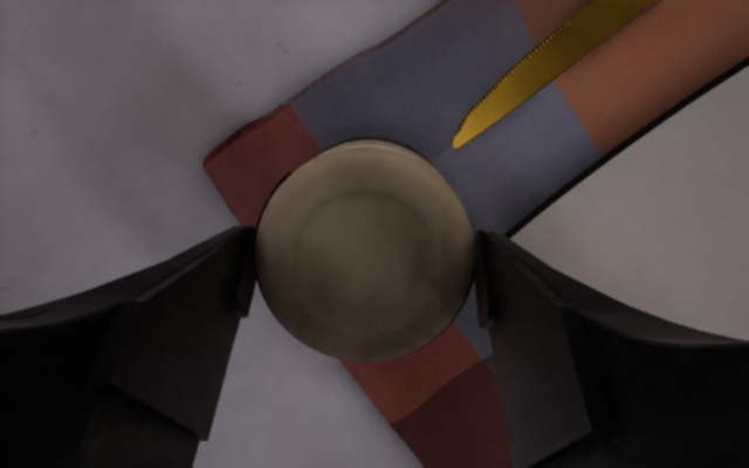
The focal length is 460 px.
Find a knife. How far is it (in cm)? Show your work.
Location: (510, 90)
Endpoints: (533, 49), (556, 78)
Span in the image = √((556 − 533)² + (78 − 49)²) = 37 px
Actual span ≈ 1.7 cm
Depth = focal length × actual span ÷ span in the image = 460 × 1.7 ÷ 37 = 21.1 cm
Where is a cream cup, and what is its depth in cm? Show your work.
Location: (391, 239)
Endpoints: (306, 162), (422, 347)
Span in the image = √((422 − 306)² + (347 − 162)²) = 218 px
Actual span ≈ 6.6 cm
Depth = focal length × actual span ÷ span in the image = 460 × 6.6 ÷ 218 = 13.9 cm
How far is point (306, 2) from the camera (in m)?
0.218
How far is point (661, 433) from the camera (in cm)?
5.9
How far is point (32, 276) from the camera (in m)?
0.253
